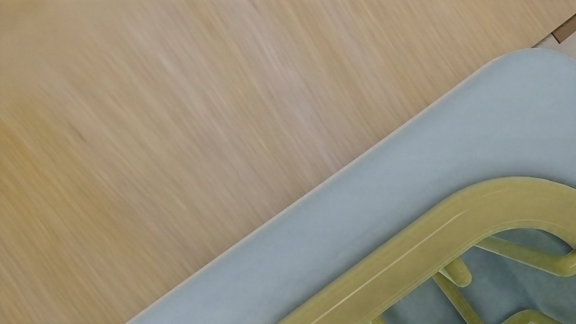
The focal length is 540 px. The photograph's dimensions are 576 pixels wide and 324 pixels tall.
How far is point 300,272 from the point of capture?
0.403 feet

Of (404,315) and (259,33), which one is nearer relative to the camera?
(404,315)

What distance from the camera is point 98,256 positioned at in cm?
21.5

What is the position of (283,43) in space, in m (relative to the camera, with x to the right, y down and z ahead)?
(-0.002, -0.047, 0.212)

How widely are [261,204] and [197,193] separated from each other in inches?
1.02

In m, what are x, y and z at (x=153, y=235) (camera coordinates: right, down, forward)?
(-0.054, 0.029, 0.214)

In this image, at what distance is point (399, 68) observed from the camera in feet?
0.690

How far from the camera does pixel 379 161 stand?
0.126 metres

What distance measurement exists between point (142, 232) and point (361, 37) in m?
0.116

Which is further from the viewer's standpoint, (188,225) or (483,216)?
(188,225)

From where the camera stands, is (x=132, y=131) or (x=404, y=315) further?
(x=132, y=131)

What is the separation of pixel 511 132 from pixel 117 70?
154mm

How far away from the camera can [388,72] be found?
0.210m

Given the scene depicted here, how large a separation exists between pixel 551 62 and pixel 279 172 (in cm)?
11.3

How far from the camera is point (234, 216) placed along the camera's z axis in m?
0.213

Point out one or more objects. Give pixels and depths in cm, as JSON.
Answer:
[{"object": "yellow dish rack", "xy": [384, 267], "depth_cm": 11.5}]

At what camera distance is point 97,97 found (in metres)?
0.215

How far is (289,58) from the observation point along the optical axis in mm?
212
